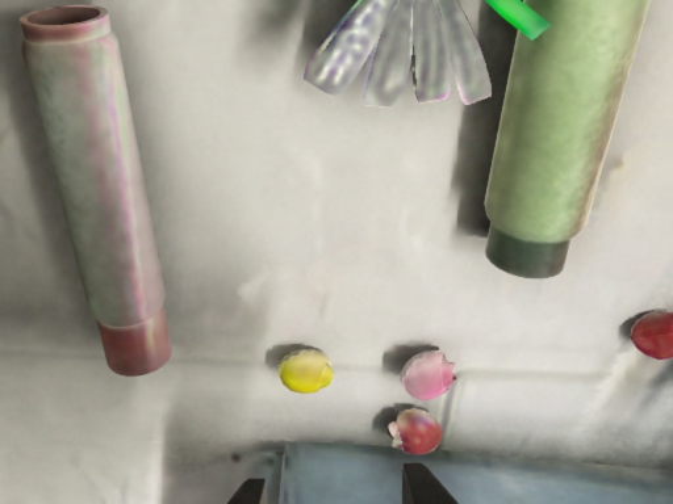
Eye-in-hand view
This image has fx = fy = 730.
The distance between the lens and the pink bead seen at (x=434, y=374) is 0.14 metres.
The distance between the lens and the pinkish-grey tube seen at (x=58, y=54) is 0.10 metres.
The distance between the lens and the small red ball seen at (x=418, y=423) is 0.15 metres.
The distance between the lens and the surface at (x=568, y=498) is 0.15 metres.
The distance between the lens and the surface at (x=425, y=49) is 0.10 metres.
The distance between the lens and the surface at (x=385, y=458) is 0.15 metres.
